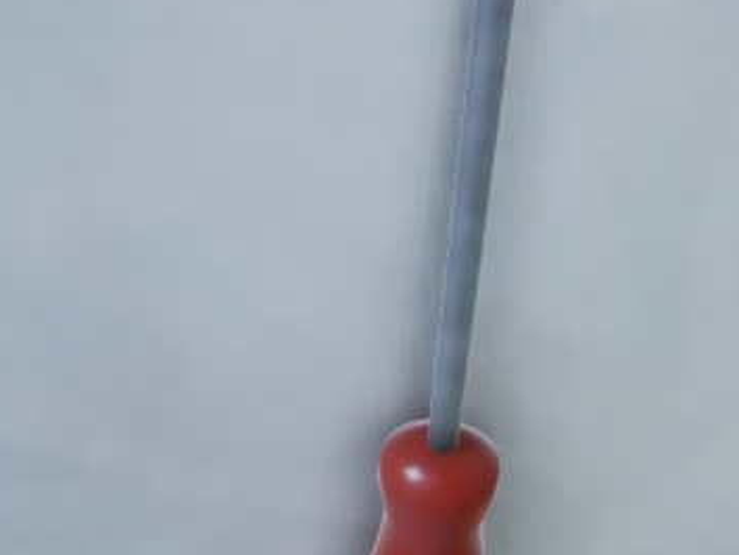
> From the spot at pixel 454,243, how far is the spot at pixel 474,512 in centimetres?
3.8
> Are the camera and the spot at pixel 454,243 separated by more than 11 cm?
Yep
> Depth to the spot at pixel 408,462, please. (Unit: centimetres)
16.1
